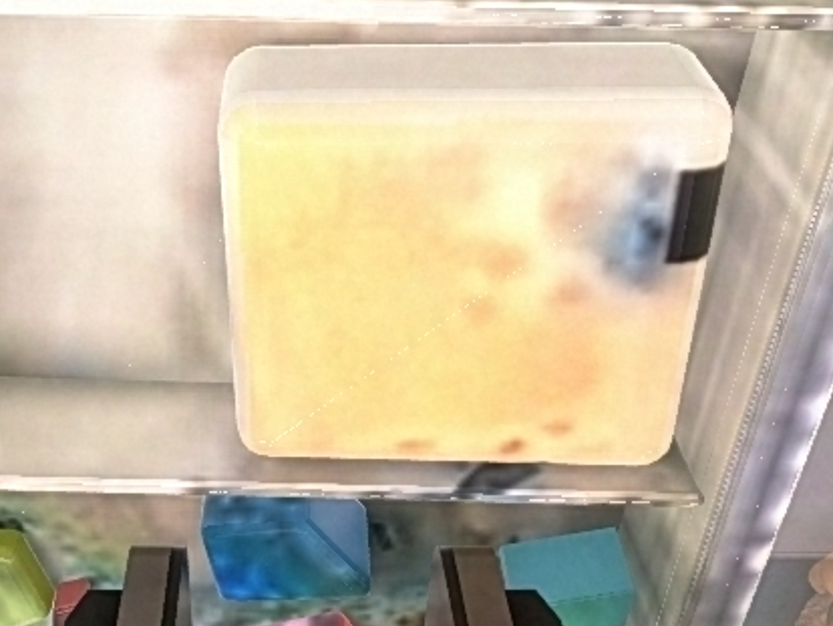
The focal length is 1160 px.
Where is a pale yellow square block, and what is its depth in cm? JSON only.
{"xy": [353, 184], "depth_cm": 11.8}
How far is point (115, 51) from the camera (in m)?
0.130
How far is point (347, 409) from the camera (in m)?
0.136
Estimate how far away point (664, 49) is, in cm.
12.3
